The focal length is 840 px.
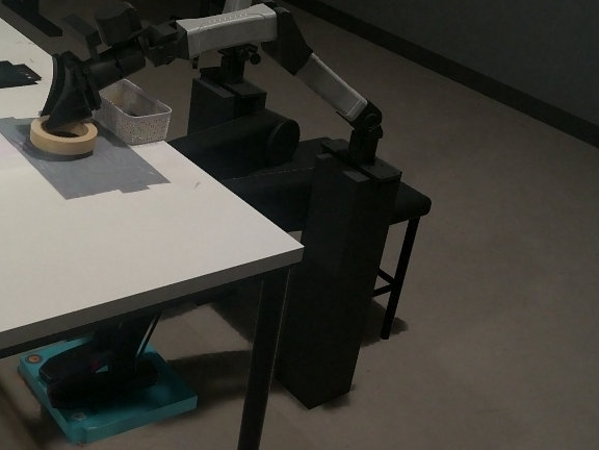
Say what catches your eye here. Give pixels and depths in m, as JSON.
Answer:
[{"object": "beige tape", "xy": [87, 133], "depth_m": 1.441}]

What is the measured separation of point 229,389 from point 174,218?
3.043 feet

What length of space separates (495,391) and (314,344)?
0.589 metres

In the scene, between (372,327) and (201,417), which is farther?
(372,327)

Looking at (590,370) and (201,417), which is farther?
(590,370)

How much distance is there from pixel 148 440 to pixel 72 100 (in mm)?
853

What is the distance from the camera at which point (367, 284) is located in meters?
2.011

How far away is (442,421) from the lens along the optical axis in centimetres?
215.1

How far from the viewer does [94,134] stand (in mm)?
1443

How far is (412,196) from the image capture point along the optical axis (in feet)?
7.239

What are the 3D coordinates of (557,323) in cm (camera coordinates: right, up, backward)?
(81.6, -31.0, -265.4)

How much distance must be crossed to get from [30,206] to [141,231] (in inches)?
6.86

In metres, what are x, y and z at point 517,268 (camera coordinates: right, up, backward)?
(0.759, -0.150, -2.929)

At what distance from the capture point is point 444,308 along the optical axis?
8.604 ft

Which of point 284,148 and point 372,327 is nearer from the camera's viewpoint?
point 284,148

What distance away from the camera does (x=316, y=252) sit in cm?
195.7

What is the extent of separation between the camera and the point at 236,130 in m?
2.106

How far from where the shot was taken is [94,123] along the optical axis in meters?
1.569
